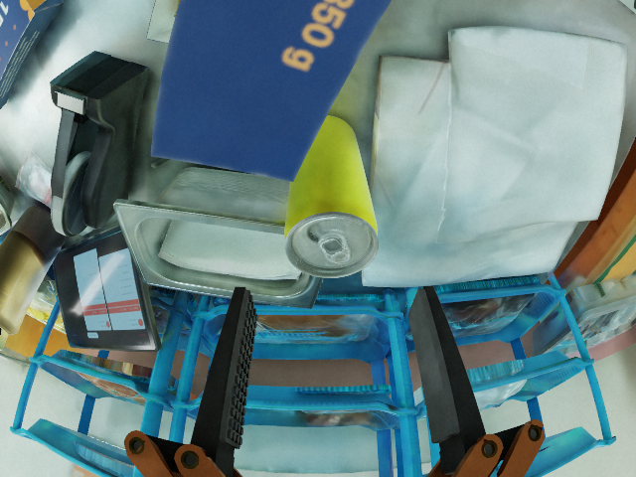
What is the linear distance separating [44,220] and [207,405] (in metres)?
0.413

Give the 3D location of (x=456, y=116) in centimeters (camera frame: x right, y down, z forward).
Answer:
(11.3, -9.9, 20.4)

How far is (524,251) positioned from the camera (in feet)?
1.083

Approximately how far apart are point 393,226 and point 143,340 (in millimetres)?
324

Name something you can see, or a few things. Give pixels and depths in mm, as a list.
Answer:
- blue basket rack (263, 402): 294 mm
- drink can (332, 200): 144 mm

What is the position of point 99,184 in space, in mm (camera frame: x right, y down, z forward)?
(-189, -47, 199)

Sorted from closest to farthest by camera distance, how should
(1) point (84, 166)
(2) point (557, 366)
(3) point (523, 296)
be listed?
1. (1) point (84, 166)
2. (2) point (557, 366)
3. (3) point (523, 296)

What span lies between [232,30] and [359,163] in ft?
0.469

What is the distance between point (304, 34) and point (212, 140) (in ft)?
0.121

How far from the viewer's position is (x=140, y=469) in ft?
0.184

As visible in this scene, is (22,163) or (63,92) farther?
(22,163)

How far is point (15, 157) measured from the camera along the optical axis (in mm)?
222

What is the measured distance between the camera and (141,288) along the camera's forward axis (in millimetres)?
296

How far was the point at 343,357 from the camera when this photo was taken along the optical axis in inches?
20.24

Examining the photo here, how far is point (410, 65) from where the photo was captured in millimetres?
182

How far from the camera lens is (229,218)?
0.193 meters

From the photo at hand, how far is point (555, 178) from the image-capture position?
228 mm

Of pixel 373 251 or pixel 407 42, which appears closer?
pixel 373 251
